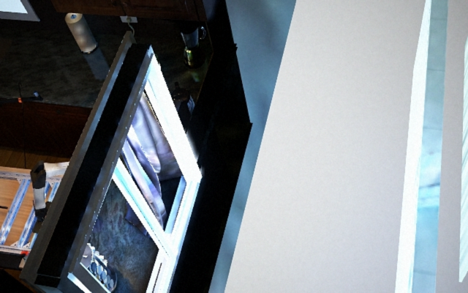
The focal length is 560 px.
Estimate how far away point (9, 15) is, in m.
4.013
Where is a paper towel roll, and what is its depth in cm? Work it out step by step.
Position in the image: (88, 40)
Opposite edges: (73, 35), (89, 27)
Size in pixels = √((89 - 73)² + (35 - 27)²) = 18 px
Actual size ≈ 11.9 cm
Depth = focal length × actual size / size in pixels = 560 × 11.9 / 18 = 370.2 cm
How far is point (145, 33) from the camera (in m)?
3.847
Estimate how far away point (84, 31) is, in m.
3.731
